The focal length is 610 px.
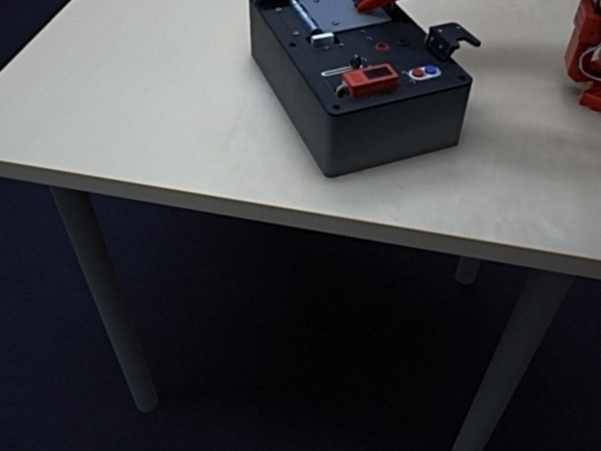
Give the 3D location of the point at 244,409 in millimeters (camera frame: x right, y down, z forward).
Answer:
(-112, 367, 1228)

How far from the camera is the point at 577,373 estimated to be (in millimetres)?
1293

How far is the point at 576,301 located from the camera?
141.5 centimetres

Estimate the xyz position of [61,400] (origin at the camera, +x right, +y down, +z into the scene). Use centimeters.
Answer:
(-48.6, 35.5, 123.5)

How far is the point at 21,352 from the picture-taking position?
1.309 m

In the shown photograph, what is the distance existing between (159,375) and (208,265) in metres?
0.304

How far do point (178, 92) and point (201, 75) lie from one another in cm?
4.4

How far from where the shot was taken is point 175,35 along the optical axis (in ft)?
2.651

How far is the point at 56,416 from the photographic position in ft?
3.977

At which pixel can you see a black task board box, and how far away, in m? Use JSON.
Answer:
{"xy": [357, 73], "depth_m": 0.581}

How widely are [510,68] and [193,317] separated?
89.1 cm

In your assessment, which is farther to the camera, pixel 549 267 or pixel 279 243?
pixel 279 243

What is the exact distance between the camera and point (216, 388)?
1.258 metres

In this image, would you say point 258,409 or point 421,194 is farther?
point 258,409

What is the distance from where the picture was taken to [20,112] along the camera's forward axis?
693 mm

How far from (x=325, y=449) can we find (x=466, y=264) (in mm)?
521

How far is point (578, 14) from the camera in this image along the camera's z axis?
669mm

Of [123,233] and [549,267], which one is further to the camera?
[123,233]
